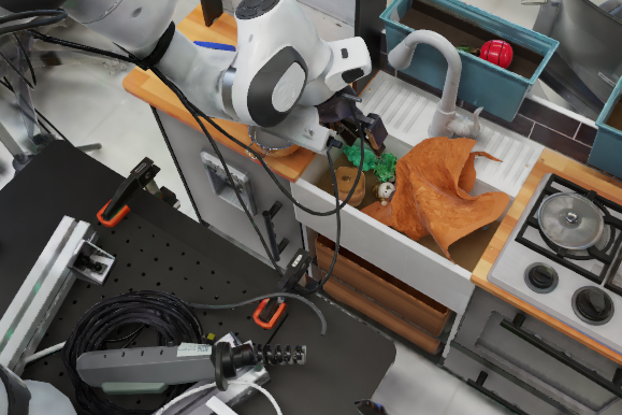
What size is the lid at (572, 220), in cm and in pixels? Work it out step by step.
Actual size ≈ 9.9 cm
Edges: (538, 220), (603, 220)
Size in pixels = 603 − 538 = 65 px
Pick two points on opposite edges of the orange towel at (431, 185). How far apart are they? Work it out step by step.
Actual size ≈ 17.3 cm
Edges: (397, 160), (484, 225)
Size in pixels = √((484 − 397)² + (225 − 160)²) = 109 px
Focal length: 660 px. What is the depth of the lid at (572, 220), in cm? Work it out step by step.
Distance = focal length × actual size ÷ size in pixels = 660 × 9.9 ÷ 65 = 100.5 cm
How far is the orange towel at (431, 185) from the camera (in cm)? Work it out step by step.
Distance = focal length × actual size ÷ size in pixels = 660 × 17.3 ÷ 109 = 104.8 cm
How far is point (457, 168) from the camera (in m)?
1.046
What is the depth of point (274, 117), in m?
0.864
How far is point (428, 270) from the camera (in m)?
1.077
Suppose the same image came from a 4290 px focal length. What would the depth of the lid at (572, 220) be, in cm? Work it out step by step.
Distance = focal length × actual size ÷ size in pixels = 4290 × 9.9 ÷ 65 = 653.4 cm
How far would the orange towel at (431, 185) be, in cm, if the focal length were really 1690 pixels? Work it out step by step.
Distance = focal length × actual size ÷ size in pixels = 1690 × 17.3 ÷ 109 = 268.2 cm
